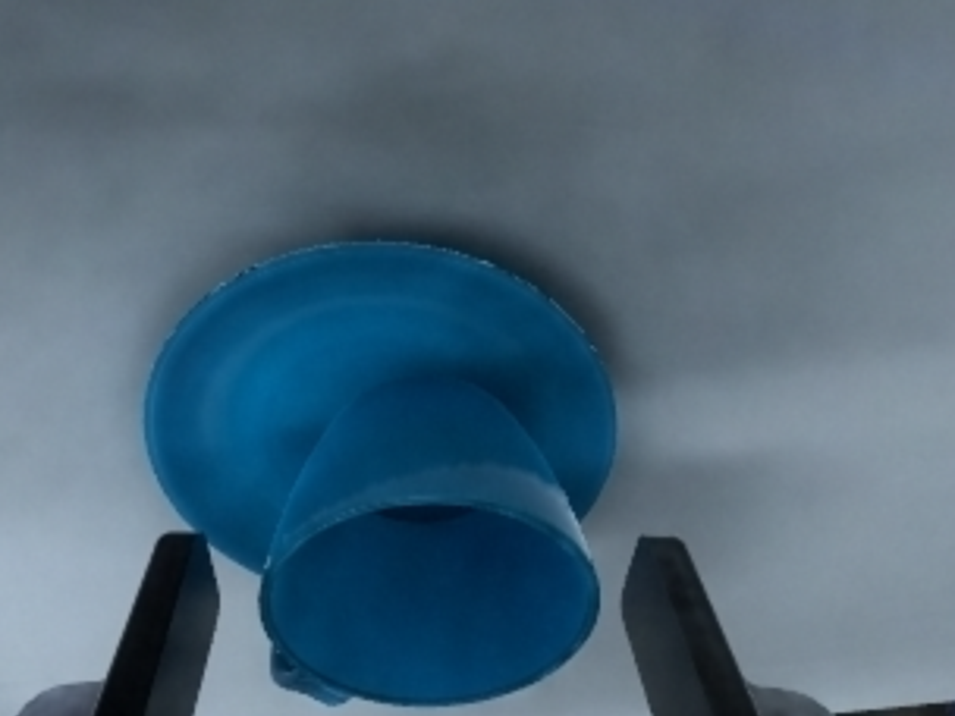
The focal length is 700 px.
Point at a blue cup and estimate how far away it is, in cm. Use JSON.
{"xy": [444, 491], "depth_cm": 10.3}
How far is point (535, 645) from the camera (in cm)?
13.4
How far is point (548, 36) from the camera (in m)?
0.109
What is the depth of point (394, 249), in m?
0.120
